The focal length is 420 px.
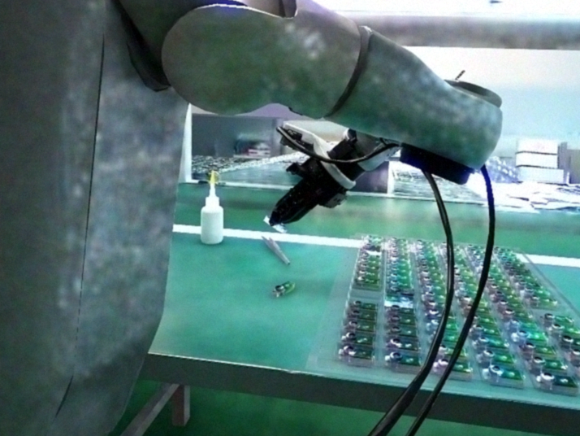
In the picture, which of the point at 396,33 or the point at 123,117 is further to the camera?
the point at 396,33

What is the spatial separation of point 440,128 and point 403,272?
0.35 metres

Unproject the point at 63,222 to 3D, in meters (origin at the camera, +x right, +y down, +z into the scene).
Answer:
(-0.098, 0.001, 0.194)

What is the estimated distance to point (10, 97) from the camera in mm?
181

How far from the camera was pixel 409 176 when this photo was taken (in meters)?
1.19

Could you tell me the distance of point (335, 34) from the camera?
0.22 meters

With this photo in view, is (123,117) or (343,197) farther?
(343,197)

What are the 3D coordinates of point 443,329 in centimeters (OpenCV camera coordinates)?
(10.0, 7.0, 27.0)

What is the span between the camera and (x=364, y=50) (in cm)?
23.7

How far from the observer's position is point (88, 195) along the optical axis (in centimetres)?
20.0

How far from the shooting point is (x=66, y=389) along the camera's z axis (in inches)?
8.28

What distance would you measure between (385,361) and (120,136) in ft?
0.99

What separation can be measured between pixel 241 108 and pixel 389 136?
101 mm

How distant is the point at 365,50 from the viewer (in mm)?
235

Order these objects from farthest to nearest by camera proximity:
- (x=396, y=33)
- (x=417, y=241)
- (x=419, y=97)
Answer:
(x=396, y=33), (x=417, y=241), (x=419, y=97)

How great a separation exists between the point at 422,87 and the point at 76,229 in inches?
8.08

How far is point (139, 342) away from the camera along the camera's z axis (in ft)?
0.87

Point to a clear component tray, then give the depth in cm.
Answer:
[577, 359], 38.7 cm
